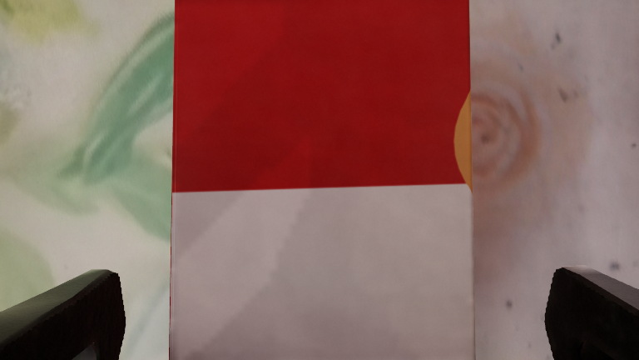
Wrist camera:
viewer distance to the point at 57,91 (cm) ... 19.0
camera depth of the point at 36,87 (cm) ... 19.0
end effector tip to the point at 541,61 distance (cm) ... 12.4
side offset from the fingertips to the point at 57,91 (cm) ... left: 8.6
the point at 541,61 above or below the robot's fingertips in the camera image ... above
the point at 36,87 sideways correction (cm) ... left: 9.3
